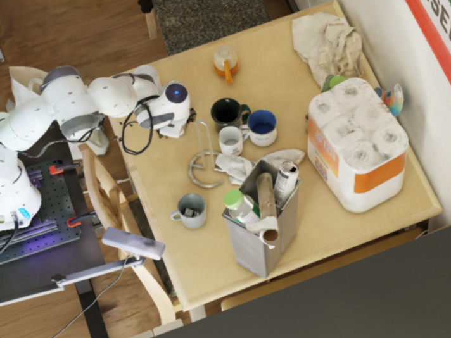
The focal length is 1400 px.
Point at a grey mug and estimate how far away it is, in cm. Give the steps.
Pixel: (190, 202)
Opposite edges: (184, 224), (199, 195)
Apparent size = sqrt((199 - 184)^2 + (224 - 195)^2) = 33 px
Actual size: about 10.8 cm
Distance from the camera = focal length * actual size / apparent size = 1400 * 10.8 / 33 = 458.2 cm
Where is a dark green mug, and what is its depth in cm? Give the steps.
Pixel: (225, 109)
Opposite edges: (212, 118), (250, 107)
Apparent size = sqrt((250 - 212)^2 + (118 - 107)^2) = 40 px
Actual size: about 13.5 cm
Distance from the camera = focal length * actual size / apparent size = 1400 * 13.5 / 40 = 472.5 cm
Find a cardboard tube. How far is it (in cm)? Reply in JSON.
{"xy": [268, 221], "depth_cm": 401.2}
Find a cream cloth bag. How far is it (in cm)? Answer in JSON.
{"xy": [325, 31], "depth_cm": 475.2}
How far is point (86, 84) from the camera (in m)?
5.67
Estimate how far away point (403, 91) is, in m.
4.53
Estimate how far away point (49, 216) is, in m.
4.49
